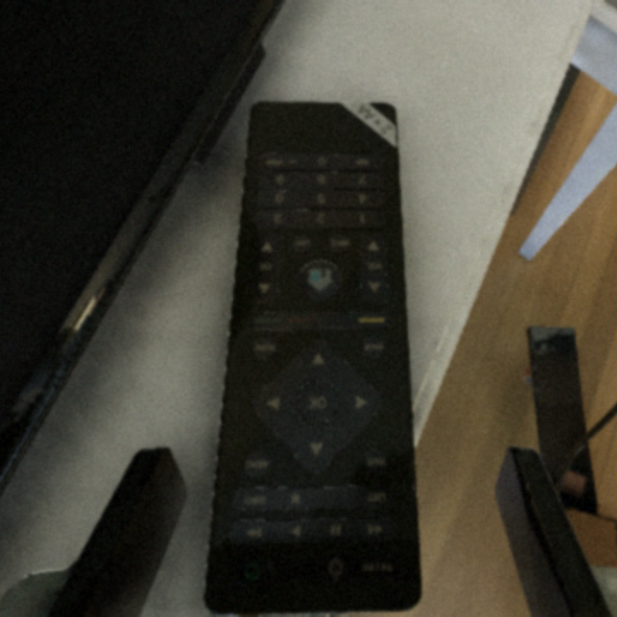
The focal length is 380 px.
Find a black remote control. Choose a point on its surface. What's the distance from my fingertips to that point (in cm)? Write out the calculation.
Where the fingertips would meet: pixel (341, 429), depth ≈ 11.2 cm
Black remote control: pixel (347, 369), depth ≈ 11.1 cm
Ahead = object depth − fingertip depth = 11.1 − 11.2 = -0.1 cm
Right of the fingertips ≈ 0.2 cm
Down from the fingertips ≈ -1.8 cm
Straight-line distance = √(ahead² + right² + down²) = √((-0.1)² + 0.2² + (-1.8)²) = 1.8 cm
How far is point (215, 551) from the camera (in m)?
0.097
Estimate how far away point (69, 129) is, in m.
0.097
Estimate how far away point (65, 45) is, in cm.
9.4
